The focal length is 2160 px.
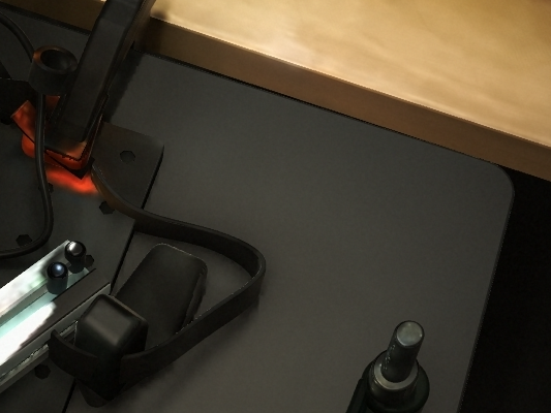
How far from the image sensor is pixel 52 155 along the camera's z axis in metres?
0.852

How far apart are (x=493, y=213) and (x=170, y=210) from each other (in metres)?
0.133

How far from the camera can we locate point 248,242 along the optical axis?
0.866 m

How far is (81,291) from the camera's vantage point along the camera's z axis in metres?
0.803

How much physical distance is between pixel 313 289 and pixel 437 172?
7.8cm

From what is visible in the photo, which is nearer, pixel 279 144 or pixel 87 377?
pixel 87 377

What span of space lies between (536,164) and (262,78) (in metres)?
0.124

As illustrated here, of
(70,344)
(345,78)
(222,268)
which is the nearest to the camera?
(70,344)

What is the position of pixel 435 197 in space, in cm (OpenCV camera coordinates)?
(6.6, -0.4, 88.7)

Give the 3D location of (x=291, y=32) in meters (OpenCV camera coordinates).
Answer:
(0.007, -0.075, 0.930)

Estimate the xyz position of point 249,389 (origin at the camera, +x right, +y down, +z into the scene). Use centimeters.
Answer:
(-1.0, 7.1, 83.3)

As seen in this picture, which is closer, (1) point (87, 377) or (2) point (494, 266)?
(1) point (87, 377)

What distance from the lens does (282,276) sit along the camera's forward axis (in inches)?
33.84

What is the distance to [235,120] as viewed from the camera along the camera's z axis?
0.894 metres

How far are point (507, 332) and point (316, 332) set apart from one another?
87.5cm

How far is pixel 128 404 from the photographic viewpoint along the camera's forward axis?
0.823m

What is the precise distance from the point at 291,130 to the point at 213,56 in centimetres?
6.2

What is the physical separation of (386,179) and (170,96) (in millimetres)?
96

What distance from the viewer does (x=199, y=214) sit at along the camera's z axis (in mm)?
869

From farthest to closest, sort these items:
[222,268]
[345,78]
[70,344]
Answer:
1. [345,78]
2. [222,268]
3. [70,344]

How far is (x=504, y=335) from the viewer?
1.705 metres

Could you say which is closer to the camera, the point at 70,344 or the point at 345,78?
the point at 70,344

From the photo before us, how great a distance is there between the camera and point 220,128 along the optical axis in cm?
89.1
